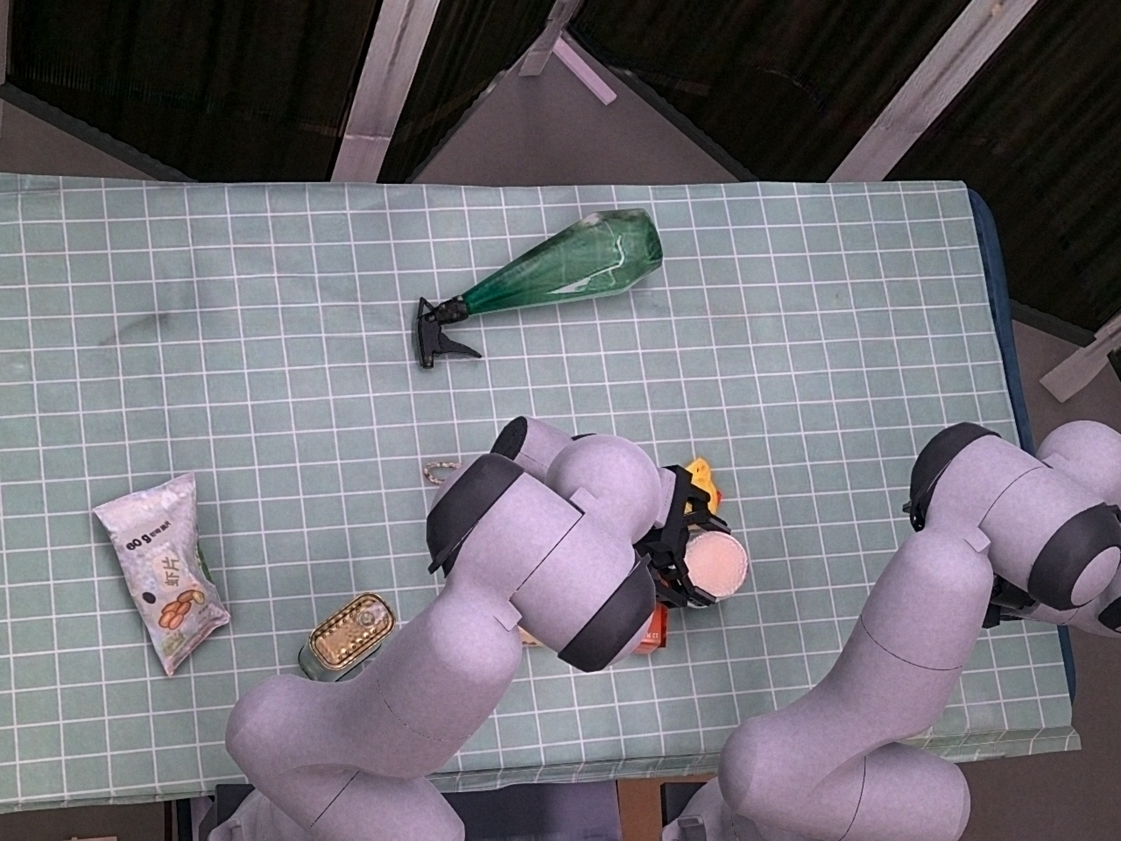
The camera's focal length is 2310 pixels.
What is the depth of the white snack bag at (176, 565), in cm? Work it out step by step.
True size ≈ 17.3 cm
Edges: (142, 490), (207, 635)
Apparent size = √((207 - 142)² + (635 - 490)²) = 159 px
Distance from the camera = focal length × true size / apparent size = 2310 × 17.3 / 159 = 251.3 cm
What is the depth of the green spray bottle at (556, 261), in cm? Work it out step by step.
True size ≈ 8.1 cm
Edges: (544, 240), (579, 300)
Apparent size = √((579 - 544)² + (300 - 240)²) = 69 px
Distance from the camera = focal length × true size / apparent size = 2310 × 8.1 / 69 = 271.2 cm
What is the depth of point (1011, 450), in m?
2.191
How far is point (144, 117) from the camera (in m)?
3.185
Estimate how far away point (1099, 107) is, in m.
3.068
